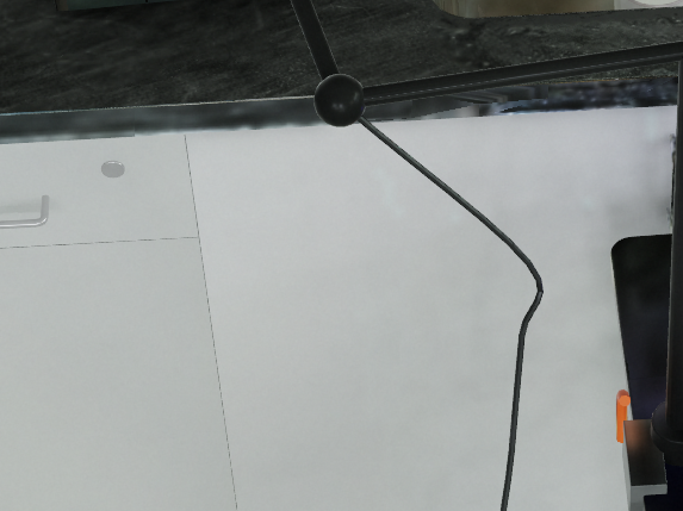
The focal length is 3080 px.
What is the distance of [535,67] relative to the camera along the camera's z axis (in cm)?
227.3

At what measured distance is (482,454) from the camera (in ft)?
10.47

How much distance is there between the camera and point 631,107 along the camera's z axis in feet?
9.12

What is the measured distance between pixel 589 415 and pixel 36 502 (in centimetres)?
58.8

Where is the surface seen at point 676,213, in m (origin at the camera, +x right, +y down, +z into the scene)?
(0.261, -0.033, 2.400)

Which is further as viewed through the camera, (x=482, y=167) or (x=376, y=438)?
(x=376, y=438)

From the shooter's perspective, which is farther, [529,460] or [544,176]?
[529,460]

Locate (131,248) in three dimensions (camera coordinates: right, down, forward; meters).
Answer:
(-0.199, -0.007, 2.929)

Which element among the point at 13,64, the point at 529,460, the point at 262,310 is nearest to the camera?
the point at 13,64

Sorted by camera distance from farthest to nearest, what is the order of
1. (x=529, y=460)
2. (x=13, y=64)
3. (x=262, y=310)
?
(x=529, y=460), (x=262, y=310), (x=13, y=64)

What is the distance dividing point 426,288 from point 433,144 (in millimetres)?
206

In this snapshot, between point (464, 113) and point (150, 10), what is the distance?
30.9cm

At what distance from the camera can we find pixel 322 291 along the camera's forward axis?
117.51 inches

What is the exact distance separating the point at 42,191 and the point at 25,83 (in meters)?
0.12

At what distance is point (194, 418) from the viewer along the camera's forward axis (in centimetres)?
313.3

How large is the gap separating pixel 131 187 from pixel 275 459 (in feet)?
1.46

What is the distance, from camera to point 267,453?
10.436 feet

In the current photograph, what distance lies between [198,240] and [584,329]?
40.4 cm

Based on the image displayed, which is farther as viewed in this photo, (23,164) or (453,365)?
(453,365)

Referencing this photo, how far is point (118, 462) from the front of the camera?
318.6 centimetres

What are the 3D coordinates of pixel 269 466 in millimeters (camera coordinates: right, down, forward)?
(-74, 219, 3198)

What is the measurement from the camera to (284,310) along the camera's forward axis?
300.5cm

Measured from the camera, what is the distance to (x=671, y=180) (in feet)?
9.28
